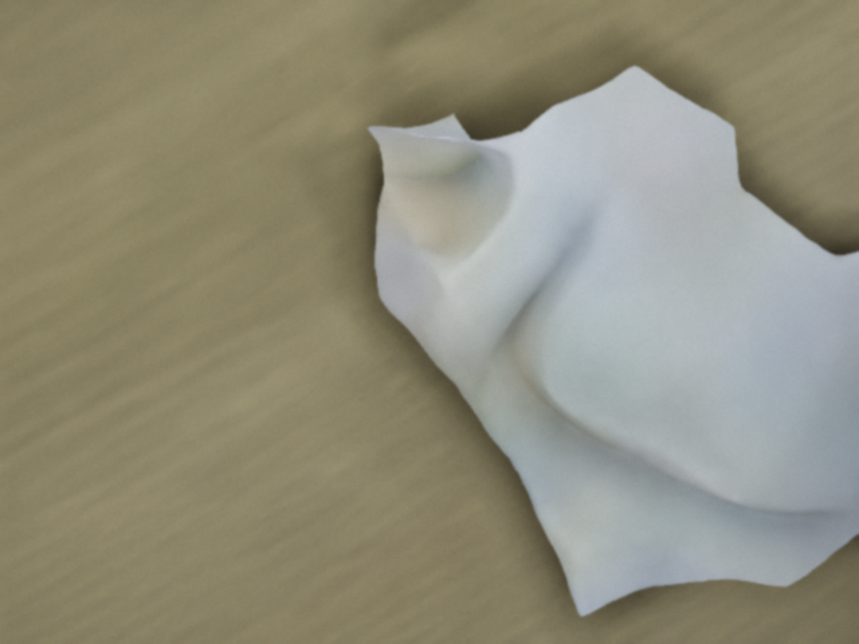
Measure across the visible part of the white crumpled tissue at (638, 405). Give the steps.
True span ≈ 8.9 cm
Edges: (592, 90), (664, 584)
Span in pixels = sqrt((664 - 592)^2 + (584 - 90)^2) = 499 px
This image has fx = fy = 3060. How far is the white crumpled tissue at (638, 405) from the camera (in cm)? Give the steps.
Distance = focal length * true span / span in pixels = 3060 * 8.9 / 499 = 54.6 cm
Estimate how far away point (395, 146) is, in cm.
53.7
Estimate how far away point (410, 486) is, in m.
0.556
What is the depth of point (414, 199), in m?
0.544
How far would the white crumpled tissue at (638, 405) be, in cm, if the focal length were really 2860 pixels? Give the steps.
Distance = focal length * true span / span in pixels = 2860 * 8.9 / 499 = 51.0 cm
